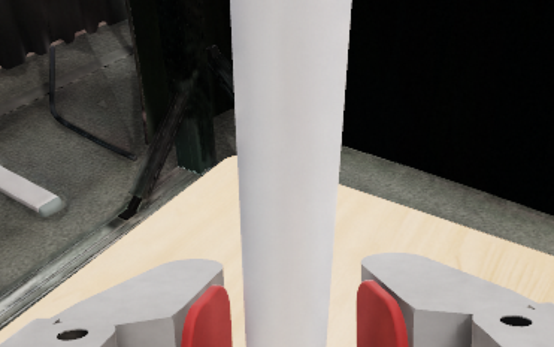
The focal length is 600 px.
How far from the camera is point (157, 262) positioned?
1.561ft

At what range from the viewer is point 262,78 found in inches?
3.64

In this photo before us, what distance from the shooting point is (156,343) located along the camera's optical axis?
125 millimetres

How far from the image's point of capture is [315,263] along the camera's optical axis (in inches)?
4.44

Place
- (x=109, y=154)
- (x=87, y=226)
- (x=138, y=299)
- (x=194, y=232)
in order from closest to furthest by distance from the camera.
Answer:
1. (x=138, y=299)
2. (x=194, y=232)
3. (x=87, y=226)
4. (x=109, y=154)

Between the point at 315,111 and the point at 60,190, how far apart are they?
1653 millimetres

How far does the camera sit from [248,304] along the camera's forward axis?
122 mm

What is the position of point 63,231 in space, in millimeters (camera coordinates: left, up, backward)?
(532, -144, -1488)

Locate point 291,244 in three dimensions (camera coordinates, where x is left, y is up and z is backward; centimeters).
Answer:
(-0.3, -1.3, -10.8)

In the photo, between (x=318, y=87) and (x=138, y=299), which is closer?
(x=318, y=87)

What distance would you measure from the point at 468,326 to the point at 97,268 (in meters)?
0.40

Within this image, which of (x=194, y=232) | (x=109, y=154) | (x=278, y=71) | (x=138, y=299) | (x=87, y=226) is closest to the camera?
(x=278, y=71)

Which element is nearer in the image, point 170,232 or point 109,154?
point 170,232

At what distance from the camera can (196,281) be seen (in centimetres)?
14.9

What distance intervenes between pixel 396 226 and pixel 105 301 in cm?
39.9

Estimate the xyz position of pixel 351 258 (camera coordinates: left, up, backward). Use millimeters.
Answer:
(-60, -68, -476)

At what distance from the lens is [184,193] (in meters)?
0.56

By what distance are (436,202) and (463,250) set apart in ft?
3.65

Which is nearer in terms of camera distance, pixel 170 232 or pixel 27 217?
pixel 170 232

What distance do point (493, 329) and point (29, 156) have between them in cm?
185.1

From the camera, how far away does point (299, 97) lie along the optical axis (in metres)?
0.09

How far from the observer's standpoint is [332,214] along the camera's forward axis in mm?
111

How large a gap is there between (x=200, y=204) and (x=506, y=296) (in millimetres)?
428
